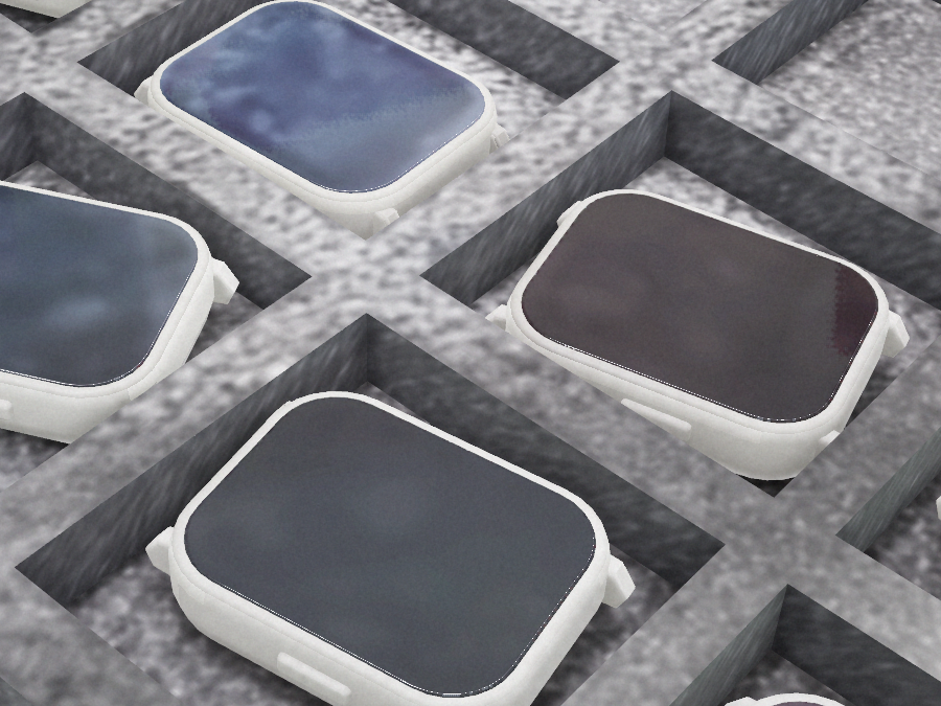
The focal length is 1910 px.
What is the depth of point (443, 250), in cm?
26.3
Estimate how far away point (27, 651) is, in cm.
21.3
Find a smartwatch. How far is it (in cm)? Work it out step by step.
Location: (293, 550)
Endpoints: (218, 471), (562, 659)
Apparent size = √((562 − 218)² + (659 − 471)²) = 392 px
Actual size ≈ 4.8 cm
Distance = focal length × actual size ÷ apparent size = 1910 × 4.8 ÷ 392 = 23.4 cm
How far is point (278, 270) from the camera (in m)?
0.26
